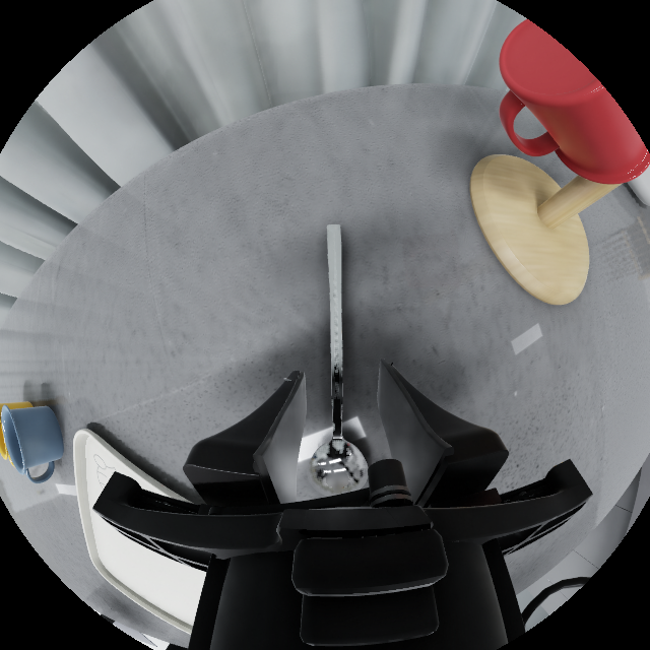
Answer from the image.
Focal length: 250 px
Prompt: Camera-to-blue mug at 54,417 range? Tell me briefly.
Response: Roughly 15.0 centimeters.

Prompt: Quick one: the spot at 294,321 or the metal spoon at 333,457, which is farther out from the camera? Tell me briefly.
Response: The spot at 294,321 is further away.

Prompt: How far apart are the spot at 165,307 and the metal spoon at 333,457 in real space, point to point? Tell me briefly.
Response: Around 15.4 centimeters.

